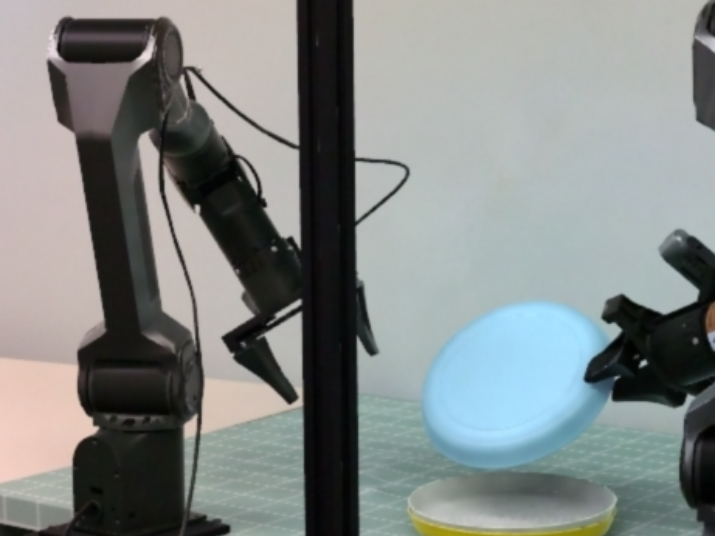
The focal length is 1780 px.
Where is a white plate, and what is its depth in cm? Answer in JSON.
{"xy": [526, 507], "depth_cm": 160.9}
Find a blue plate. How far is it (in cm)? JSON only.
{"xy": [517, 355], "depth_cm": 157.7}
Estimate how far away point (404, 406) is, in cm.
216.1
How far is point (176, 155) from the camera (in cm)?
162.1
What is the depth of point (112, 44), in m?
1.44
